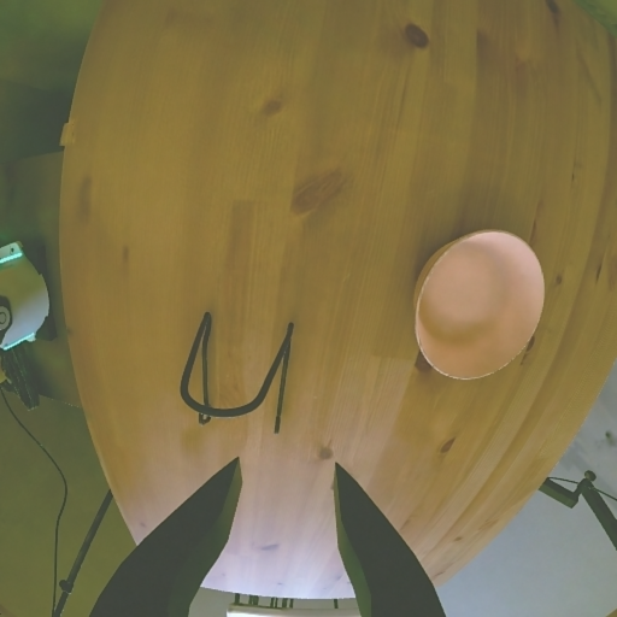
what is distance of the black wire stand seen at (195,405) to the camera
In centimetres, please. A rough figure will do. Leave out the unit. 15
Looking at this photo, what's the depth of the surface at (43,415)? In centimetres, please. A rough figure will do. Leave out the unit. 77
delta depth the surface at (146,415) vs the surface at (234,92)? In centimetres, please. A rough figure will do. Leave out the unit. 10
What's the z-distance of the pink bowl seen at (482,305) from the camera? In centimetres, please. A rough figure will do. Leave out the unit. 27
